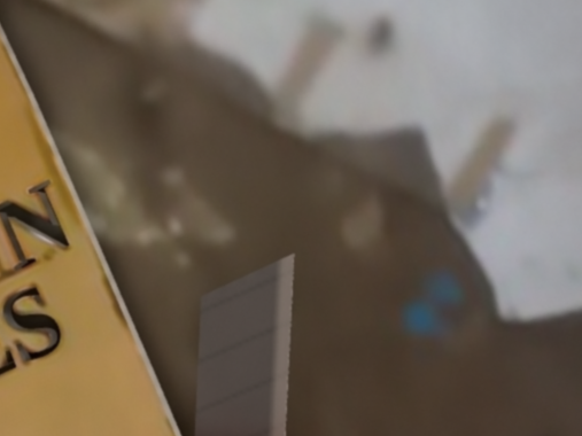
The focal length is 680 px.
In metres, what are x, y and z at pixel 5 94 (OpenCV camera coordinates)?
(-0.067, -0.029, 0.157)

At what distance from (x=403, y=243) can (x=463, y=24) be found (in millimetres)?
49

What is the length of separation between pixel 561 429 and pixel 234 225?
0.086 m

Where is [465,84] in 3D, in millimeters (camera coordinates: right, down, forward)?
(38, -29, 157)

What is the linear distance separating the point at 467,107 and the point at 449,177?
0.016 meters

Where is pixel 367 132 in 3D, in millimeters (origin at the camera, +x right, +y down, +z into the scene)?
(17, -19, 158)

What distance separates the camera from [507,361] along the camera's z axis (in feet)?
0.505

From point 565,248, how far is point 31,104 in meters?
0.124

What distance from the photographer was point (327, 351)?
156mm

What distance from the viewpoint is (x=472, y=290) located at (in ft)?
0.509

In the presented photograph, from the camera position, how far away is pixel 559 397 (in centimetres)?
15.3

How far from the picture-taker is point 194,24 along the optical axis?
0.161 meters

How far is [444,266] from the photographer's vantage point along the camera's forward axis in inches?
6.13

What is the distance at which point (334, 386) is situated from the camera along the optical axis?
155 millimetres

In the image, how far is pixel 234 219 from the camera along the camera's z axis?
6.23 inches

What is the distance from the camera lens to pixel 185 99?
0.160 metres
